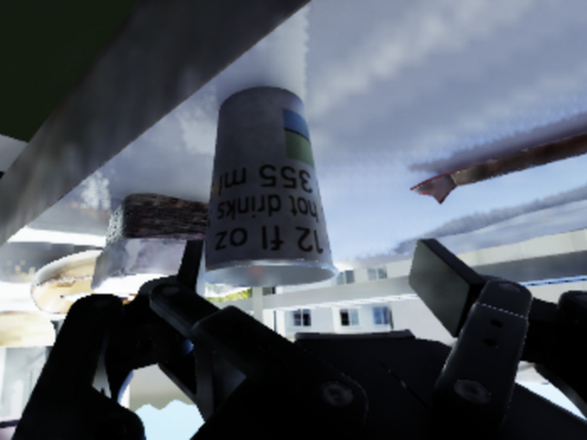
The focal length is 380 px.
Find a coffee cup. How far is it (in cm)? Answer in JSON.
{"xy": [273, 140], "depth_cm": 22.5}
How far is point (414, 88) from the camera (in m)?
0.243
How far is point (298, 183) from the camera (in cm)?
22.0
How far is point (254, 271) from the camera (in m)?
0.281
